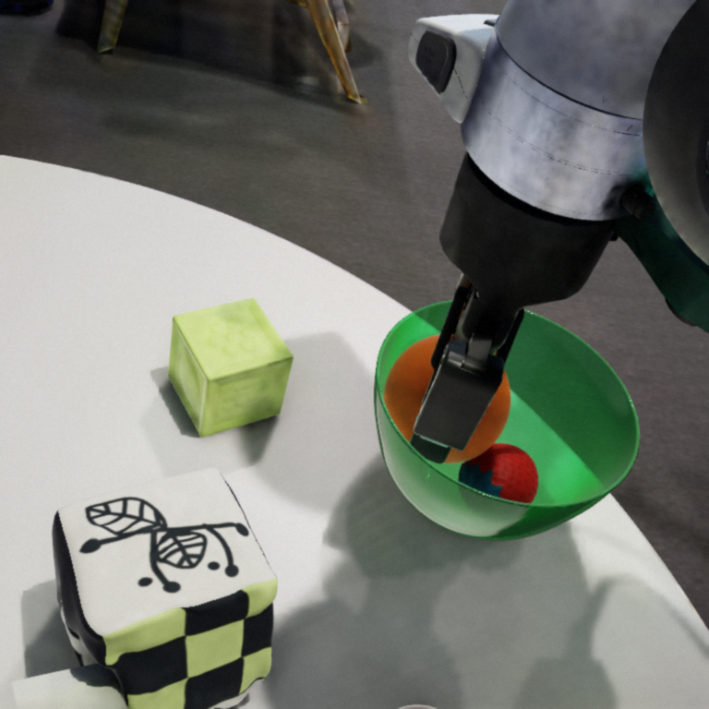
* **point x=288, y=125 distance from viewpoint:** 2.176 meters
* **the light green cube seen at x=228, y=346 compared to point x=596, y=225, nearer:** Point x=596, y=225
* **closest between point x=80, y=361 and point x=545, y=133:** Point x=545, y=133
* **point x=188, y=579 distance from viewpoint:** 0.337 meters
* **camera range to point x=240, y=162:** 2.011 meters
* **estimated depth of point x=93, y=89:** 2.095 meters
